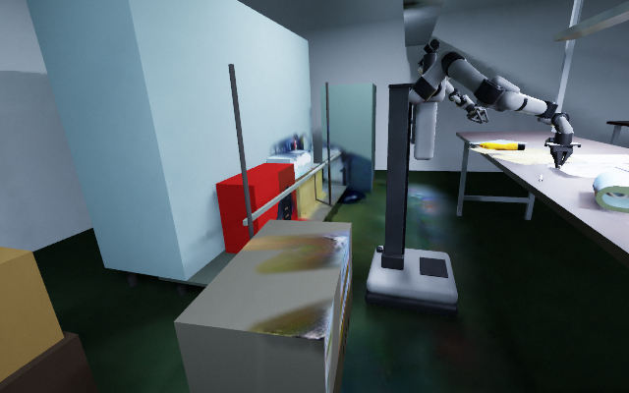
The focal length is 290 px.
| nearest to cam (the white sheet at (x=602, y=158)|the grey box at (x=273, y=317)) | the grey box |
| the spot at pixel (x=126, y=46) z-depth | 1.37 metres |
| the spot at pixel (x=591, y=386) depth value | 1.19 metres |
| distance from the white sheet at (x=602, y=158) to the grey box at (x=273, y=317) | 1.72 metres |
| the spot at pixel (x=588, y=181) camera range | 1.08 metres |
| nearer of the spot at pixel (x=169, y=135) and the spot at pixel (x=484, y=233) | the spot at pixel (x=169, y=135) |
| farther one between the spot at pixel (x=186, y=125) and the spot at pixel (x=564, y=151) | the spot at pixel (x=186, y=125) |
